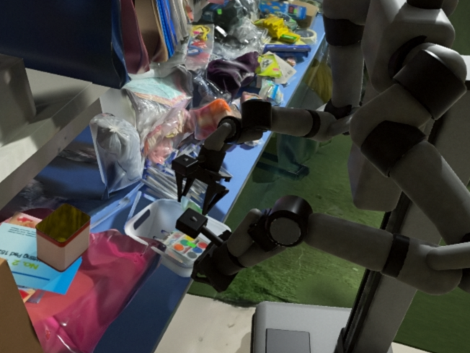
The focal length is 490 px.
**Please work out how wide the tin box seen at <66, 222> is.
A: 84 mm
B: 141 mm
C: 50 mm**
B

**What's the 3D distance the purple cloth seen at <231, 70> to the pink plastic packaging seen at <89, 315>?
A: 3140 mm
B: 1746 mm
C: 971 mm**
C

